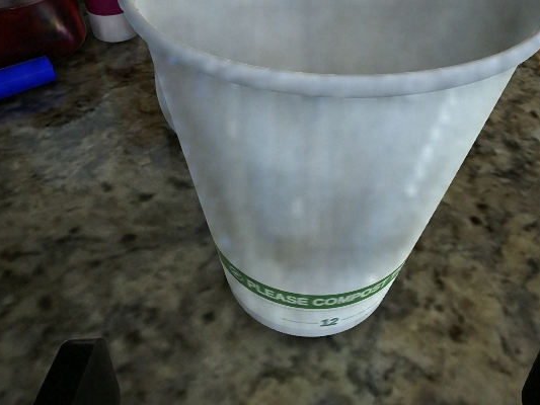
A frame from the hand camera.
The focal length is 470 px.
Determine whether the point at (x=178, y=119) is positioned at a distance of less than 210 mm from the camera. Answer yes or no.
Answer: yes
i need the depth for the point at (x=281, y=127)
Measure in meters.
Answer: 0.082 m
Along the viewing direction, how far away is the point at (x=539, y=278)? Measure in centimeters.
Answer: 17.3 cm
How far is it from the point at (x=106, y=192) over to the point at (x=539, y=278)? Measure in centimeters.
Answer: 17.7 cm
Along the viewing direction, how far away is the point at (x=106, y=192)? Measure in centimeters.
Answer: 20.5 cm
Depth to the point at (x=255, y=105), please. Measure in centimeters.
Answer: 8.0 cm
